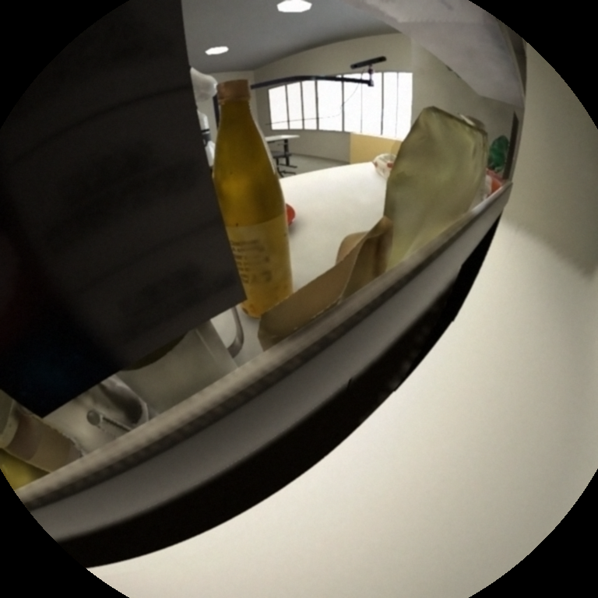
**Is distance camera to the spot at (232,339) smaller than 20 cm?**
no

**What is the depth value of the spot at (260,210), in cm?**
about 20.4 cm

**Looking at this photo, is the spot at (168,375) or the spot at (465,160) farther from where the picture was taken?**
the spot at (465,160)

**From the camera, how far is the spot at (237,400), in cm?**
about 13.2 cm

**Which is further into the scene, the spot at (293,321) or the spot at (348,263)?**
the spot at (348,263)

